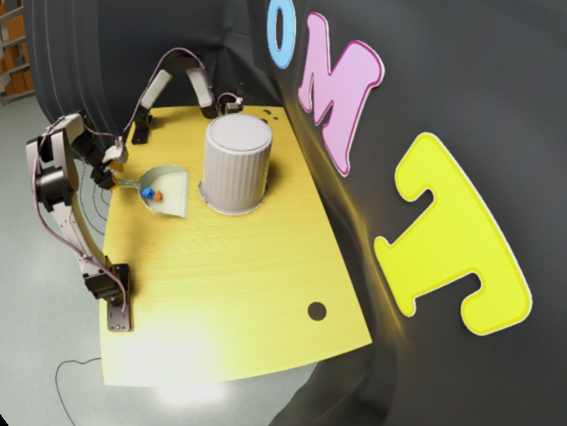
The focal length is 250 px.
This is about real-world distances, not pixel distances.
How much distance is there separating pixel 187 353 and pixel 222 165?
52.1 centimetres

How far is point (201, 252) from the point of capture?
72.6 cm

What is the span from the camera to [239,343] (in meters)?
0.598

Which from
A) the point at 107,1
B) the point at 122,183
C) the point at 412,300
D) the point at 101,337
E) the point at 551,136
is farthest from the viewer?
the point at 107,1

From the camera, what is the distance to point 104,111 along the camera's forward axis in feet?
4.276

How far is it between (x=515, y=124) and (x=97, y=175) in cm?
86.9

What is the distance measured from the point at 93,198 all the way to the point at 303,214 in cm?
162.0

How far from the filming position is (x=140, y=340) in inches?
20.97

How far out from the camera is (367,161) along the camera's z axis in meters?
0.447

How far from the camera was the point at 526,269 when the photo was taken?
0.158m

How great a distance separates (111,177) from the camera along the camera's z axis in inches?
23.40

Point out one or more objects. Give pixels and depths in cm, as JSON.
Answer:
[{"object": "ribbed garbage bin", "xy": [229, 148], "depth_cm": 62.6}]

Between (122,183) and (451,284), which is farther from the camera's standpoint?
(122,183)

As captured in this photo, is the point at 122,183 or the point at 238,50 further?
the point at 238,50

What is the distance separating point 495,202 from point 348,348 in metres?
0.613

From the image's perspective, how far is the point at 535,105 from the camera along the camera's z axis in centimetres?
12.7

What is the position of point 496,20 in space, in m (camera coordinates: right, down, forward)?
(0.214, -0.195, 0.128)

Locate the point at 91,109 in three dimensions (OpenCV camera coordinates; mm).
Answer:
(-1331, -696, 1244)
